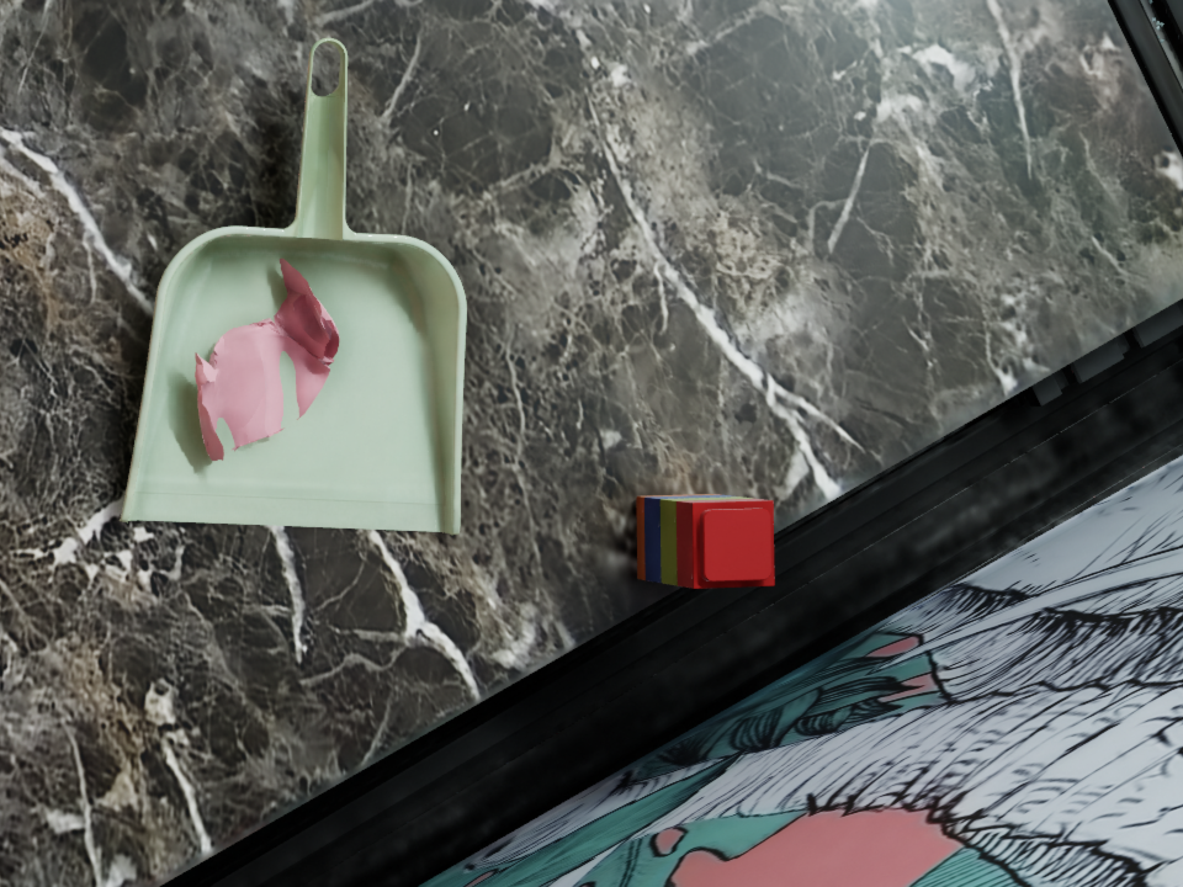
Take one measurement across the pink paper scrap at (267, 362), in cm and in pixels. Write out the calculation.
Real size ≈ 6.6 cm
Opposite edges: (202, 435), (321, 304)
Size in the image = √((321 - 202)² + (435 - 304)²) = 177 px
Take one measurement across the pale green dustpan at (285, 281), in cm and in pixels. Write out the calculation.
Real size ≈ 11.5 cm
Opposite edges: (161, 277), (463, 289)
Size in the image = √((463 - 161)² + (289 - 277)²) = 302 px
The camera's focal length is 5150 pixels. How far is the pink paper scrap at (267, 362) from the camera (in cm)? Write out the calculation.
Depth = focal length · real size / size in the image = 5150 · 6.6 / 177 = 192.0 cm
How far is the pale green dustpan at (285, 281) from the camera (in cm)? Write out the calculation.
Depth = focal length · real size / size in the image = 5150 · 11.5 / 302 = 196.1 cm
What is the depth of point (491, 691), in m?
1.952
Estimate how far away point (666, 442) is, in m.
1.968
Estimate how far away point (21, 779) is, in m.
1.900
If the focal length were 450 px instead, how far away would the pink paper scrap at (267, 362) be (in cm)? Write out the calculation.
Depth = focal length · real size / size in the image = 450 · 6.6 / 177 = 16.8 cm
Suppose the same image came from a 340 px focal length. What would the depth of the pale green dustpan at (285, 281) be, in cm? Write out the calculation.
Depth = focal length · real size / size in the image = 340 · 11.5 / 302 = 12.9 cm
